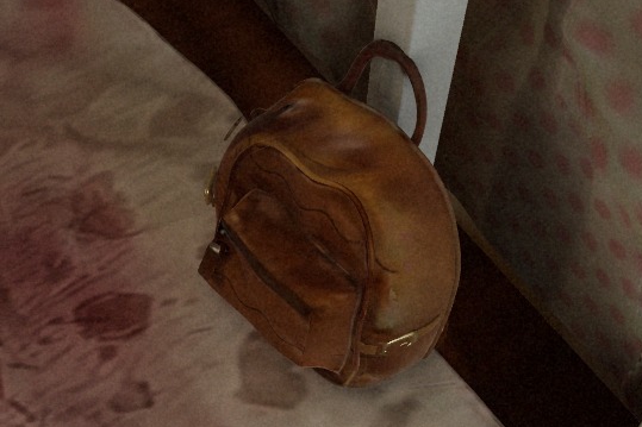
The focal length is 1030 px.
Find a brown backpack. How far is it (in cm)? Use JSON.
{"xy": [362, 198], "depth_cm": 70.8}
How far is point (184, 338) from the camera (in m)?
0.840
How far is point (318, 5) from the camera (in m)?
1.073
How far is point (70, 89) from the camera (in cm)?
97.7
